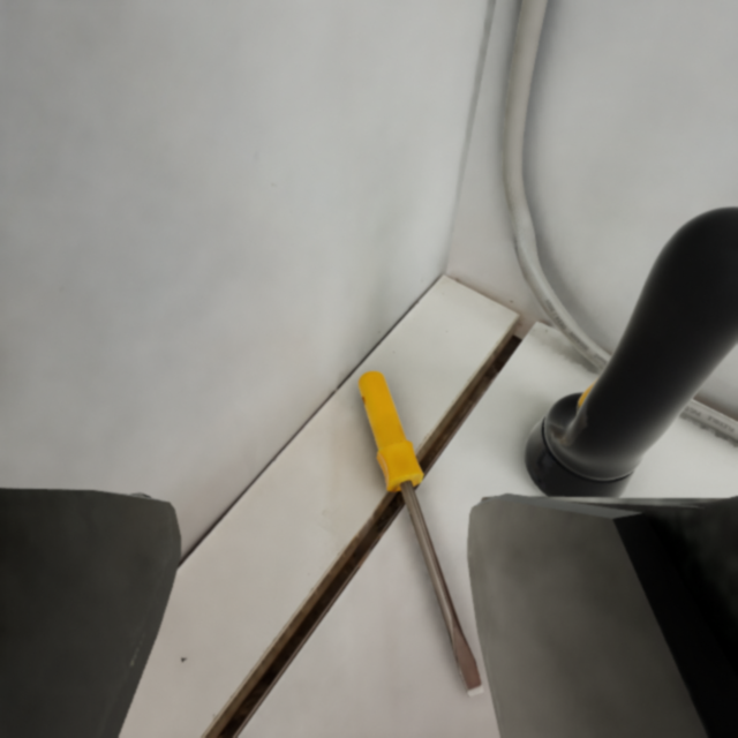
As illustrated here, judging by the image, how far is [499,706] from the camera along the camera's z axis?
3.00 inches

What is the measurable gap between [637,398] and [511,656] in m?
0.147

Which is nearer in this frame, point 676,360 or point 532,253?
point 676,360

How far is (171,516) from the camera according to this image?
96mm

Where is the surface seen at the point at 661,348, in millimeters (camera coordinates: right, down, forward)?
(85, -6, 180)

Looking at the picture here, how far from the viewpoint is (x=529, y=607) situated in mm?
61

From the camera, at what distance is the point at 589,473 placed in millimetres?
241

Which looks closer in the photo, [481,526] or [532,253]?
[481,526]

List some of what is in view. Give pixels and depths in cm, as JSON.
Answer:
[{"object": "grey power cord", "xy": [514, 166], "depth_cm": 26.4}, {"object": "black rounded cylinder", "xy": [700, 328], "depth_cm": 16.7}, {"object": "yellow flat-head screwdriver", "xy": [390, 459], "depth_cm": 25.9}]

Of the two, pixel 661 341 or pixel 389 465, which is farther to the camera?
pixel 389 465

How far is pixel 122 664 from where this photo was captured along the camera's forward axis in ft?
0.255

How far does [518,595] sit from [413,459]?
19.5 cm

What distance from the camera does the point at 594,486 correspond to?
247mm

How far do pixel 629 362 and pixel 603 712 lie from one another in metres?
0.165

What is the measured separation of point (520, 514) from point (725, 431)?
264mm

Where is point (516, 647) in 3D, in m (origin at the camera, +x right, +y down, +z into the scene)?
(0.016, 0.030, 0.067)

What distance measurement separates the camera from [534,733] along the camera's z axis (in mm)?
61

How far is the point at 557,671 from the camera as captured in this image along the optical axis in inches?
2.07
